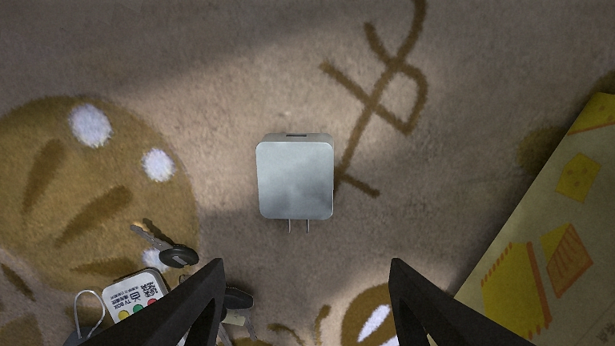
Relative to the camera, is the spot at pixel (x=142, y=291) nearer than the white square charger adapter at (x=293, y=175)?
Nope
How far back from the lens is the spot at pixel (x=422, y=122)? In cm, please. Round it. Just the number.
21
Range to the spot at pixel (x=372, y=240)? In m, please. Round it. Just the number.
0.25
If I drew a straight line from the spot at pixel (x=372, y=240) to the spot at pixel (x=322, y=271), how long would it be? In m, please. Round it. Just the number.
0.05
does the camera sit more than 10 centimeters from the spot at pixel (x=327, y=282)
Yep
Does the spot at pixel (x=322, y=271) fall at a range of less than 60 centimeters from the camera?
Yep
